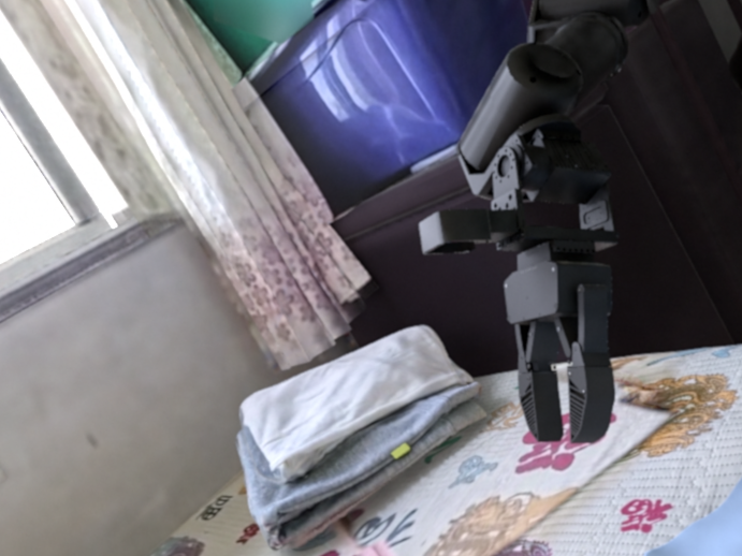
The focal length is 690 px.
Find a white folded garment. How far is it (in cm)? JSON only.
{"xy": [305, 433], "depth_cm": 99.0}
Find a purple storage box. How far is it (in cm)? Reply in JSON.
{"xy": [417, 64], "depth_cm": 105.9}
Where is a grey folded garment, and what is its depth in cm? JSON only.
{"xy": [318, 484], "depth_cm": 91.6}
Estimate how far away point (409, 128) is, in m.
1.109
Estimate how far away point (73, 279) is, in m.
1.336
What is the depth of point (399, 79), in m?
1.084
